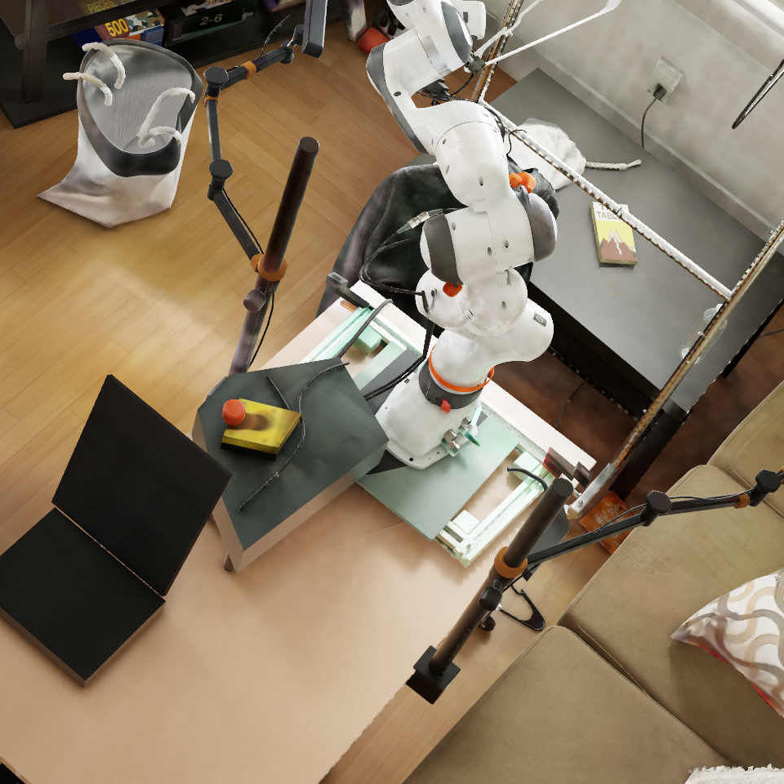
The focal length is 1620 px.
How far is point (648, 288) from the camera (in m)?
3.875
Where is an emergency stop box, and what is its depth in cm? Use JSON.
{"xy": [247, 424], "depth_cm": 285.6}
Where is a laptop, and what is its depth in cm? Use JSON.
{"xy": [84, 609], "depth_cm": 278.2}
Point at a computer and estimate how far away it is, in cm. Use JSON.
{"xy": [3, 616], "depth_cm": 276.7}
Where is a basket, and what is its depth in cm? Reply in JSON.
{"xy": [118, 173], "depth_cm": 375.9}
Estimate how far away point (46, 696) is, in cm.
272.7
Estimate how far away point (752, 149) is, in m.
4.379
